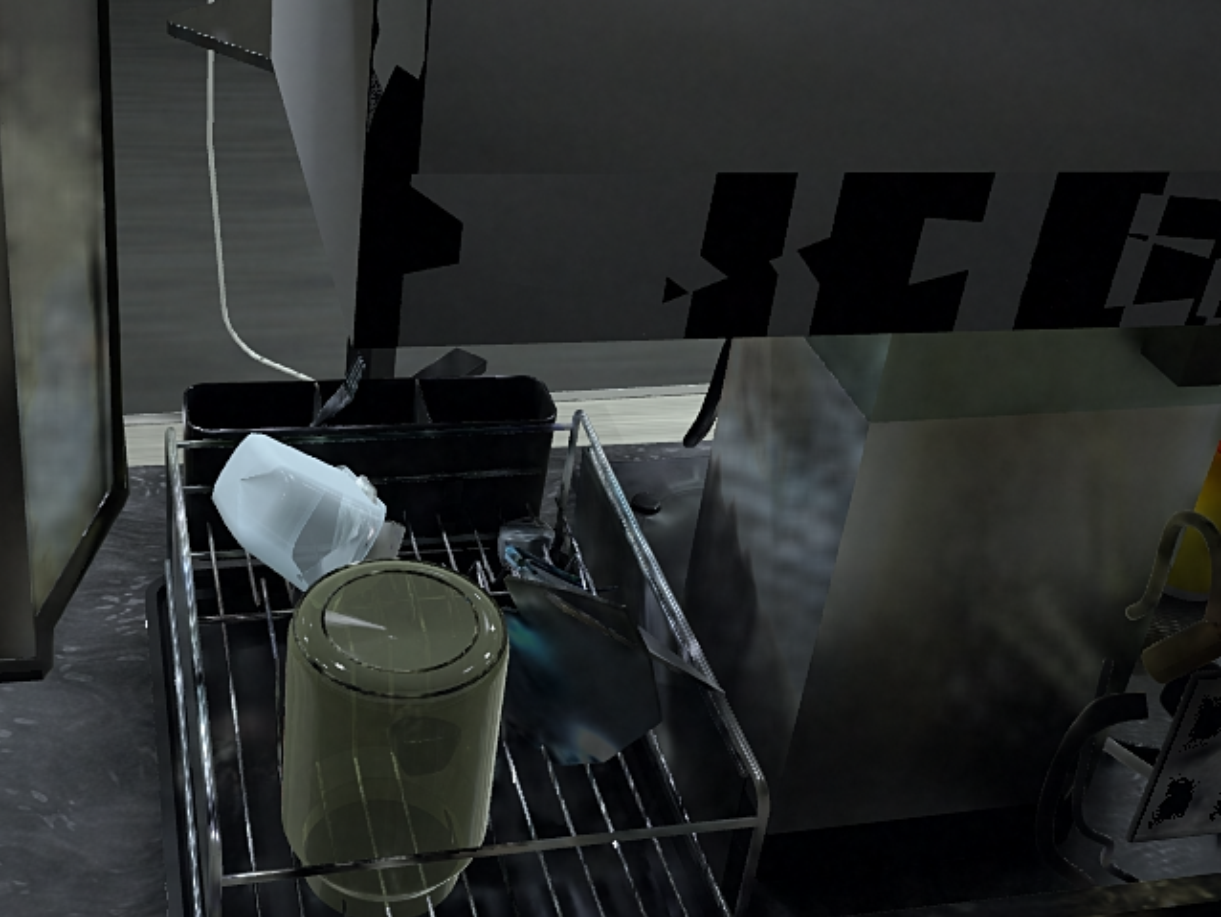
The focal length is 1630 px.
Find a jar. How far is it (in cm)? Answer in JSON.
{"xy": [412, 747], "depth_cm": 79.0}
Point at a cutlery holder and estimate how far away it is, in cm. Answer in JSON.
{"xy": [504, 408], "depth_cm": 119.1}
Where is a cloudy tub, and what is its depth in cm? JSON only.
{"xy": [261, 500], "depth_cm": 96.8}
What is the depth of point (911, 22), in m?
0.759
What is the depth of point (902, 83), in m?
0.685
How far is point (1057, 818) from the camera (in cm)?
102.3
